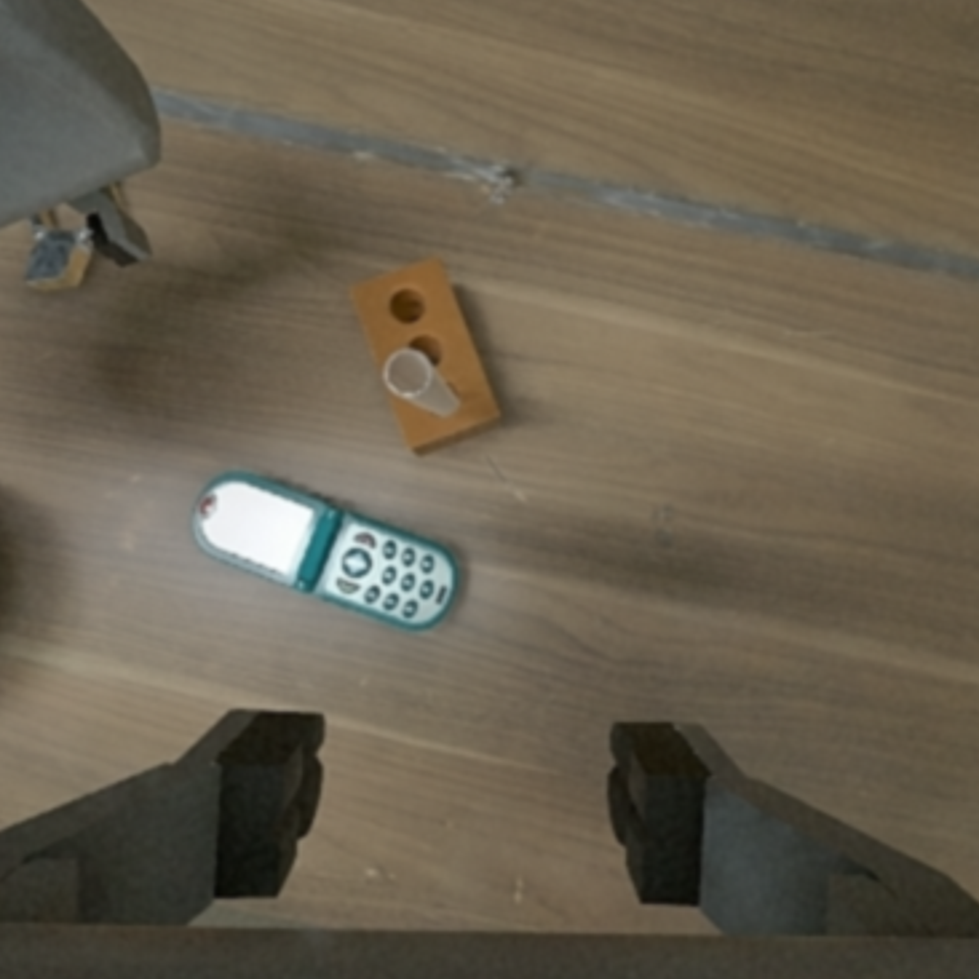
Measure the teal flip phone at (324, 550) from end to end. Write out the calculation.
Real span ≈ 15.9 cm
Edge pixels: (195, 502), (454, 598)
Span in pixels = √((454 − 195)² + (598 − 502)²) = 276 px
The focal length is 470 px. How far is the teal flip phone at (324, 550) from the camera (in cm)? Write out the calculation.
Depth = focal length × real span ÷ span in pixels = 470 × 15.9 ÷ 276 = 27.1 cm
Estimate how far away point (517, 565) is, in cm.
29.3
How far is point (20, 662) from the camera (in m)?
0.279
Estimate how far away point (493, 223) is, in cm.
31.3
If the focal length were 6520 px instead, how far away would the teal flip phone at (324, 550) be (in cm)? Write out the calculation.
Depth = focal length × real span ÷ span in pixels = 6520 × 15.9 ÷ 276 = 375.6 cm
